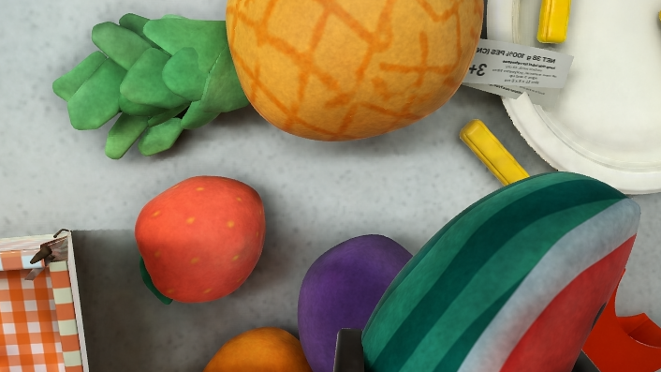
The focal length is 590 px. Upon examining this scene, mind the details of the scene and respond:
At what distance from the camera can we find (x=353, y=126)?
21.9 cm

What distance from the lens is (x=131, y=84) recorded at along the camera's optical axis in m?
0.221

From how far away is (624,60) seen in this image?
0.296 metres

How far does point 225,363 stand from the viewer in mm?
268

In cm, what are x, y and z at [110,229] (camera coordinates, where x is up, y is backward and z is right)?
(-2.0, -27.4, -10.2)

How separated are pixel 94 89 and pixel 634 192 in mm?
257

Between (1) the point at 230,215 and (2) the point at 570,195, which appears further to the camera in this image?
(1) the point at 230,215

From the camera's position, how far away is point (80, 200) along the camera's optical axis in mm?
269

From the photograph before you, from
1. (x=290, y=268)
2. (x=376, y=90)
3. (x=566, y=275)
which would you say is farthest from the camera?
(x=290, y=268)

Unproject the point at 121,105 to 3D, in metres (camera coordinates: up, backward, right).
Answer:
(0.031, -0.230, -0.082)

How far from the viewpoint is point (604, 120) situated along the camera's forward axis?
11.86 inches

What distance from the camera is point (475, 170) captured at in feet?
0.980

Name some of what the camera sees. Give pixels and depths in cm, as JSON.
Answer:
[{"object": "red toy fruit", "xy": [212, 220], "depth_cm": 23.7}, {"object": "toy fry", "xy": [554, 32], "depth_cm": 27.6}, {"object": "pineapple plushie", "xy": [414, 38], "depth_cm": 19.6}]

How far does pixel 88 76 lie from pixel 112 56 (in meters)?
0.022

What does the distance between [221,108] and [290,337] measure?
11.7cm

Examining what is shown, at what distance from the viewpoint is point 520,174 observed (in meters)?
0.292

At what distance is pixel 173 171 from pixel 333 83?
106 millimetres

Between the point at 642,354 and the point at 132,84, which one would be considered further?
the point at 642,354
